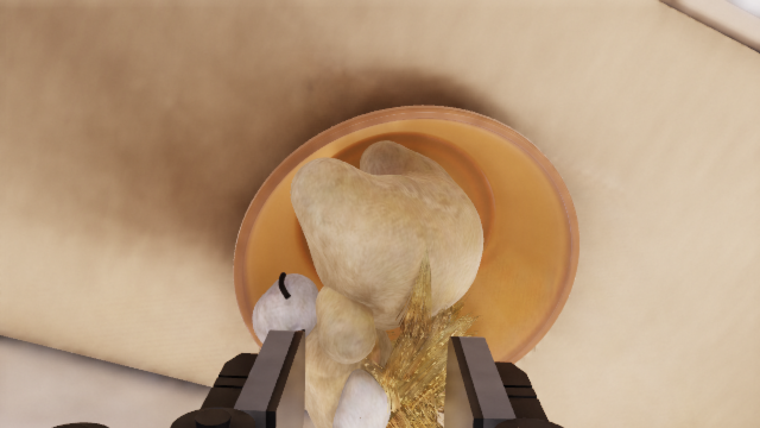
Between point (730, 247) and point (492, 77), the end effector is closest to point (492, 77).
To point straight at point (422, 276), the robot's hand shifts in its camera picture up.
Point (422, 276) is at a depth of six inches.
